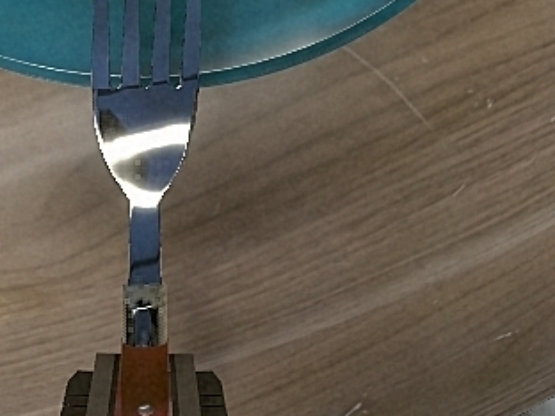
Can you tell how far the surface at <130, 160> is from the camera?
Its depth is about 13.4 centimetres.
At what distance from the camera does the red-handled fork at pixel <152, 137> appear?
About 13.4 centimetres from the camera.
When you look at this photo, can you tell me which of the two, the surface at <281, 207> or the surface at <27, 0>, is positioned farther away from the camera that took it?
That would be the surface at <281, 207>.
Find the distance between the surface at <310, 84> and the camera.
I'd estimate 20.8 centimetres.
Along the viewing direction, how far away is the surface at <429, 368>?
Maybe 26.9 centimetres.
Estimate the true distance between the surface at <130, 160> and the surface at <310, 84>.
About 9.4 centimetres, straight-line.
